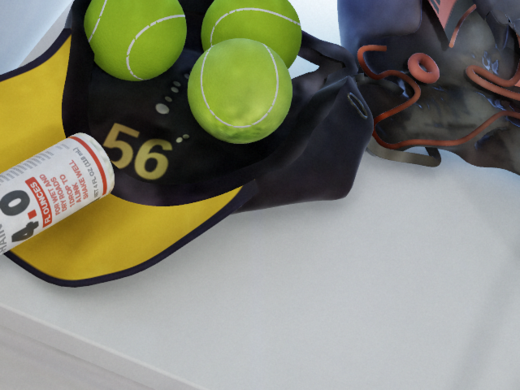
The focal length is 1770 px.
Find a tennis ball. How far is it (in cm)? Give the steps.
Location: (240, 74)
Opposite edges: (187, 91), (292, 91)
Span in the image = 292 - 187 = 105 px
Real span ~ 6.4 cm
Depth = focal length * real span / span in the image = 1770 * 6.4 / 105 = 107.9 cm
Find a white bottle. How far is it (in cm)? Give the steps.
Location: (31, 204)
Opposite edges: (28, 159), (62, 220)
Span in the image = sqrt((62 - 28)**2 + (220 - 159)**2) = 70 px
Real span ~ 4.0 cm
Depth = focal length * real span / span in the image = 1770 * 4.0 / 70 = 101.1 cm
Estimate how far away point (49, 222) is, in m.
1.01
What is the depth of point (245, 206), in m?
1.05
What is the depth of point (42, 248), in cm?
102.5
